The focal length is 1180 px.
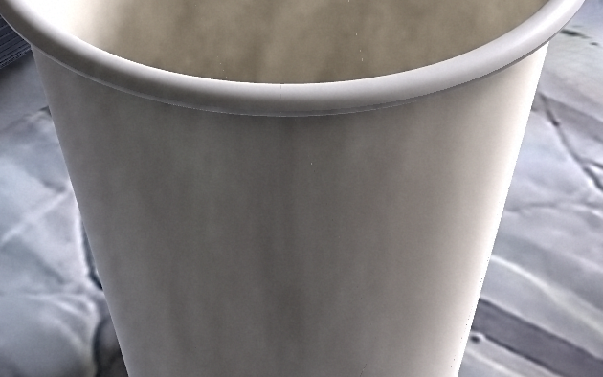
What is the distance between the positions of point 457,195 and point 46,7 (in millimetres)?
58

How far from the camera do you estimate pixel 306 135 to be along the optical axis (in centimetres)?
11.7

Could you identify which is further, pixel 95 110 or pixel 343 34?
pixel 343 34

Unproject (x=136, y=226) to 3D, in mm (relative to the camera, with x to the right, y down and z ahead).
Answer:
(-19, 4, 136)

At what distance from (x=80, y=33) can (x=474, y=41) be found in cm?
5.5

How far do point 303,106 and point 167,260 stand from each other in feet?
0.116

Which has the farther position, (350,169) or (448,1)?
(448,1)

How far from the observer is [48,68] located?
0.424ft

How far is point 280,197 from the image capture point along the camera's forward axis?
4.88 inches

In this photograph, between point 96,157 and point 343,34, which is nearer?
point 96,157

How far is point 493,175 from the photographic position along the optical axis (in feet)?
0.453

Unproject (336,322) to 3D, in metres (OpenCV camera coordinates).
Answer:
(0.004, 0.016, 0.141)

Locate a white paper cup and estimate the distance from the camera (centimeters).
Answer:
(287, 184), 12.2 centimeters

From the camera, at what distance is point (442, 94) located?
0.388 feet

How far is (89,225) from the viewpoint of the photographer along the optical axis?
0.149 metres

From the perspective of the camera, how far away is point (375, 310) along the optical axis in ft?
0.465

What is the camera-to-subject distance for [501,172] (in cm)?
14.0
